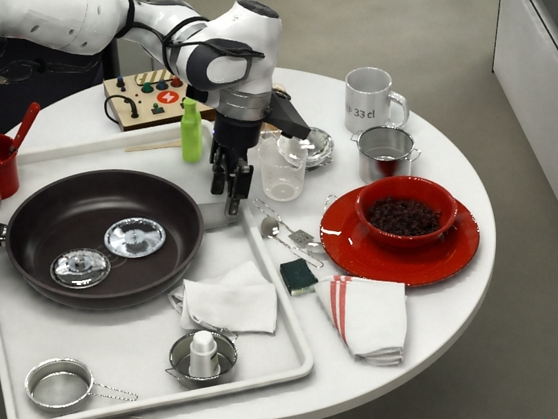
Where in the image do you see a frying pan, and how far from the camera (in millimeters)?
[30, 237], 2496 millimeters

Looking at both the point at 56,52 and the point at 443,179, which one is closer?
the point at 443,179

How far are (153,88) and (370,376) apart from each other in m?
0.788

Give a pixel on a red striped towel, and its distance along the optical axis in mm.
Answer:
(377, 321), 2314 mm

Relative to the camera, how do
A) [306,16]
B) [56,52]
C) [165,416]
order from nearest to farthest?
1. [165,416]
2. [56,52]
3. [306,16]

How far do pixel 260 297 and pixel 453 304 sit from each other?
0.303 metres

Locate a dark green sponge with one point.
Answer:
[290,272]

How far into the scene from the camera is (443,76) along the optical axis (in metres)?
4.158

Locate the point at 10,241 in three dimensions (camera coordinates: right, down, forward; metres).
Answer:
(-0.421, 0.051, 2.424)

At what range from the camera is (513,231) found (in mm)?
3660

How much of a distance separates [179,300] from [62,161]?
420 millimetres

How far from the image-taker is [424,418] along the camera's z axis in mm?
3200

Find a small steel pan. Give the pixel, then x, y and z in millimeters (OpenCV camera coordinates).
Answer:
(70, 378), at (-305, 247, 2268)

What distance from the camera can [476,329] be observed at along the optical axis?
11.166 feet

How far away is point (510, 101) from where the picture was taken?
4.037 m

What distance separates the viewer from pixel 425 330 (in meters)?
2.353

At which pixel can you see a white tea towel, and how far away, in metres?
[238,293], 2.342 metres

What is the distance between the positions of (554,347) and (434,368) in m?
0.274

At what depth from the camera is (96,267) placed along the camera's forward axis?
2435 mm

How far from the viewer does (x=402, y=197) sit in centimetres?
255.9

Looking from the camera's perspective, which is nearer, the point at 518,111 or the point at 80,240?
the point at 80,240

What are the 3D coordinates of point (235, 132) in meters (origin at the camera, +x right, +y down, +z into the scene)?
(-0.068, -0.120, 2.420)
